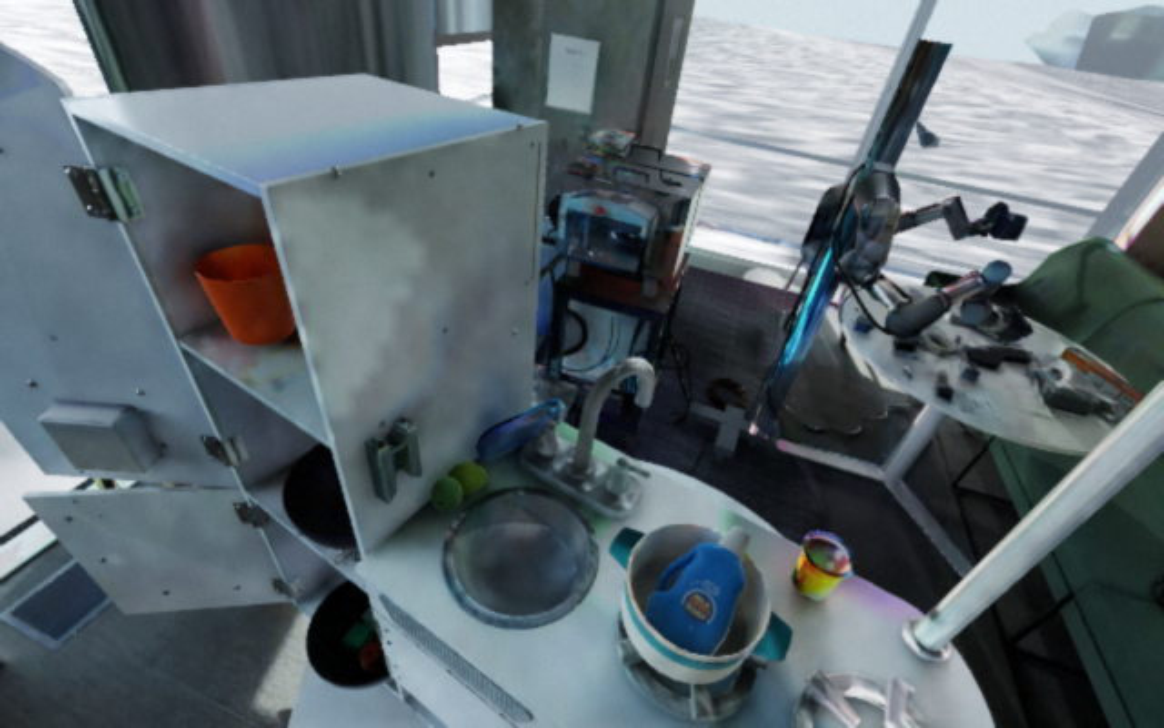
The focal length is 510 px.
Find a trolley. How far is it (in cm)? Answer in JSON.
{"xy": [635, 301], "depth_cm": 188.8}
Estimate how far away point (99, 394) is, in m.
0.572
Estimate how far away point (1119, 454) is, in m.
0.340
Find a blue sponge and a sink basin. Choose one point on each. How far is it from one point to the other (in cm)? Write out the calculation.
Blue sponge: at (522, 428), depth ≈ 60.8 cm
Sink basin: at (544, 556), depth ≈ 60.2 cm
Gap across the image ≈ 15.2 cm
Depth gap = 60.8 − 60.2 = 0.6 cm
Distance = √(gap across the image² + depth gap²) = √(15.2² + 0.6²) = 15.2 cm
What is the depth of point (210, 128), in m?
0.369
